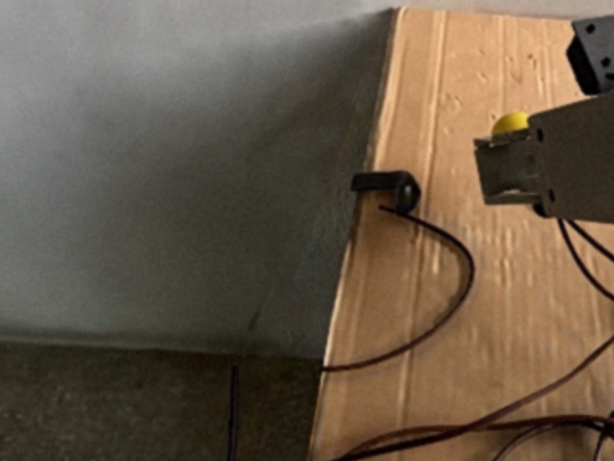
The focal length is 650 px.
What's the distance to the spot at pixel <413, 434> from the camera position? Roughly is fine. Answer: 13 inches
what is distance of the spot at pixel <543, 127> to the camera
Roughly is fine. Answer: 9 inches
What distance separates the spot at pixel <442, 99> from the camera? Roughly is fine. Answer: 18 inches
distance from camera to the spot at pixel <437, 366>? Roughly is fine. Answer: 13 inches
